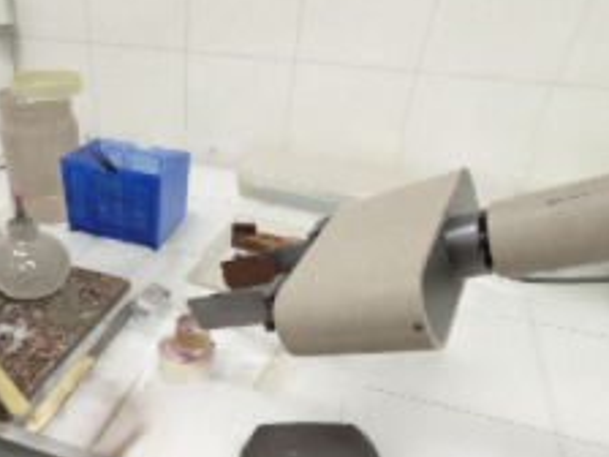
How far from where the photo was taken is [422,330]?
26.0 centimetres

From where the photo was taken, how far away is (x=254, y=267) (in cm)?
40.7

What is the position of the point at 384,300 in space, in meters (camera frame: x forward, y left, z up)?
(0.265, -0.034, -0.041)

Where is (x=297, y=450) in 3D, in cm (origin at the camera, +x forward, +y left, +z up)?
(31.8, 0.7, -14.8)

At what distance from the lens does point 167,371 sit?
1.297 feet

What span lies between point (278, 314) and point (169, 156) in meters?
0.40

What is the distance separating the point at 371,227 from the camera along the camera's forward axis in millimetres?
337

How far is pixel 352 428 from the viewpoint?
0.35 meters

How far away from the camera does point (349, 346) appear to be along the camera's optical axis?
28.1 centimetres

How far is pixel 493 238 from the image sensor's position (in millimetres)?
295

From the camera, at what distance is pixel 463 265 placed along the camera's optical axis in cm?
30.6
